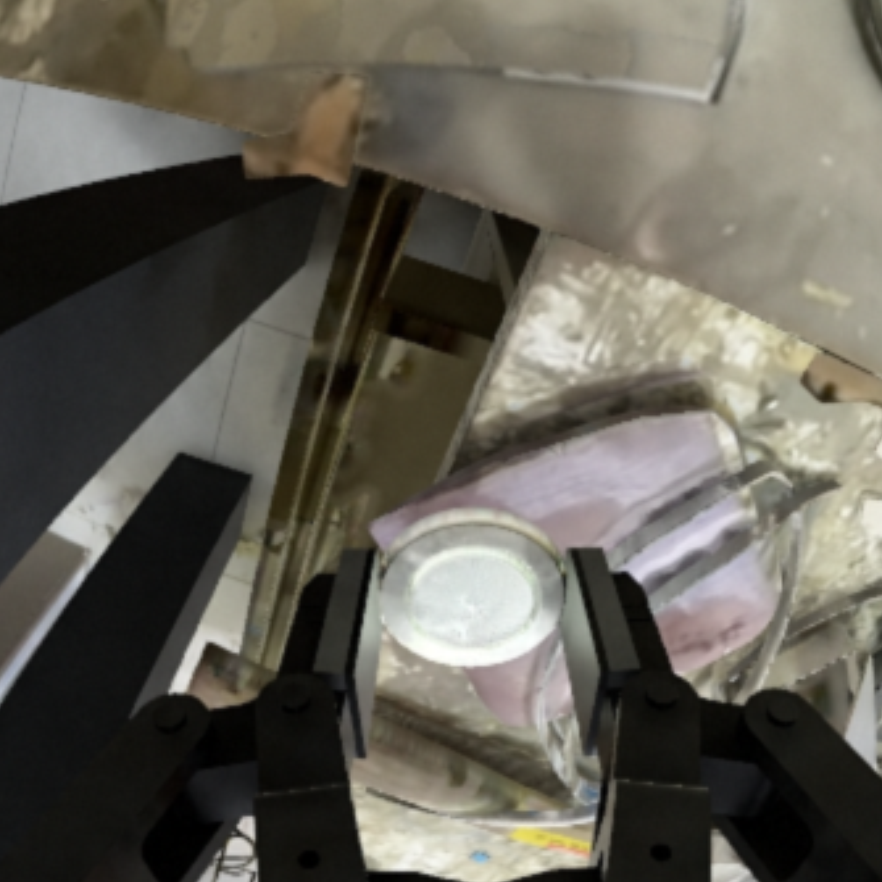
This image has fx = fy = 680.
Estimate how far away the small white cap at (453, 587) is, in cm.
13.5
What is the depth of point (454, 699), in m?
0.29
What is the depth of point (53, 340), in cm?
29.8
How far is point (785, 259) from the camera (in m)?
0.13
